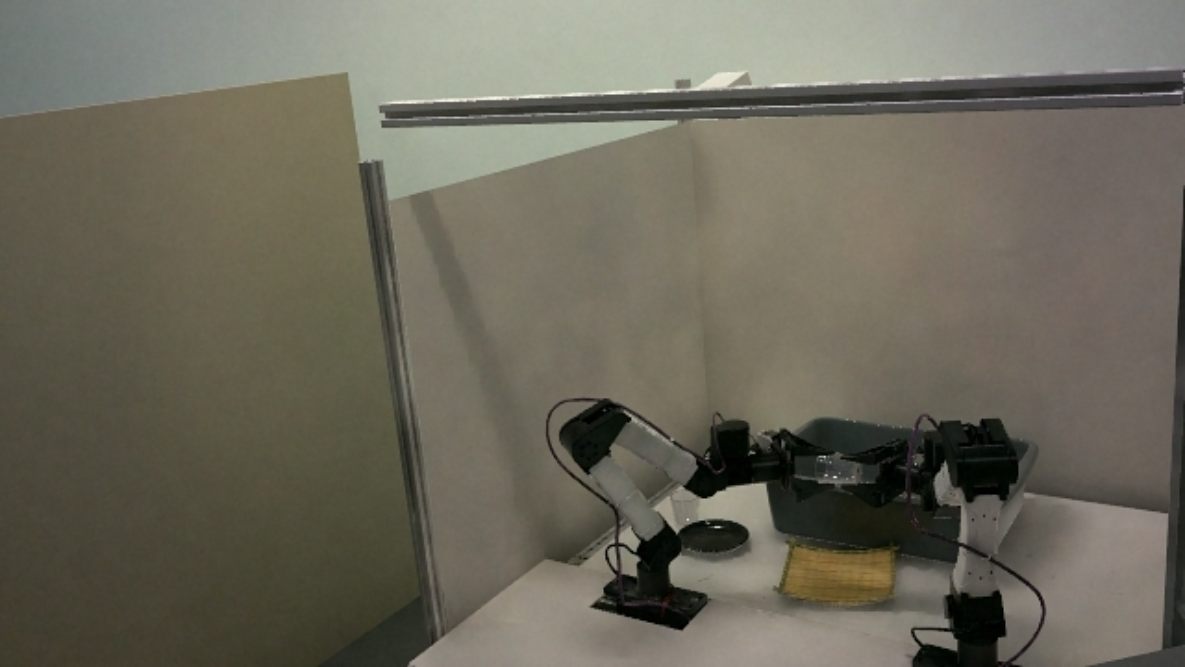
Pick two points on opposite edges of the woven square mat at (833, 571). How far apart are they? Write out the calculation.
Actual size ≈ 21.6 cm
Edge pixels: (783, 570), (895, 574)
Size in pixels = sqrt((895 - 783)^2 + (574 - 570)^2) = 112 px
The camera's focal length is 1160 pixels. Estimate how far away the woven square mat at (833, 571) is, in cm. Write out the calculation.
Depth = focal length * actual size / size in pixels = 1160 * 21.6 / 112 = 223.7 cm
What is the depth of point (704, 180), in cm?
284.1
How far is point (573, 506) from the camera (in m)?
2.515
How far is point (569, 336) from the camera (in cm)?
245.4
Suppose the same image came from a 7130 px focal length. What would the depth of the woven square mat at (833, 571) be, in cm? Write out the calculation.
Depth = focal length * actual size / size in pixels = 7130 * 21.6 / 112 = 1375.1 cm
